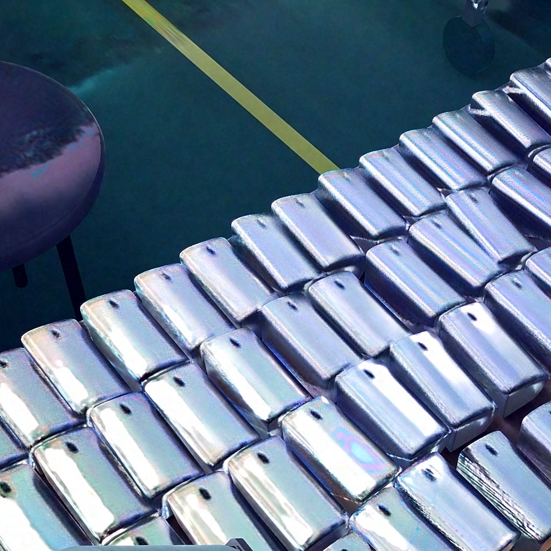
the spot at <40, 162> depth (from camera): 118.6 cm
estimated 3D distance, the spot at <40, 162> to the spot at <15, 103>: 11.1 cm
which farther the spot at <15, 103> vs the spot at <93, 445>: the spot at <15, 103>
the spot at <252, 517> vs the spot at <486, 48> nearer camera: the spot at <252, 517>
the spot at <432, 284> distance from viewpoint: 64.2 cm
camera-to-spot at <135, 466> distance: 53.8 cm
the spot at <135, 466> → the spot at <432, 284> length: 22.5 cm
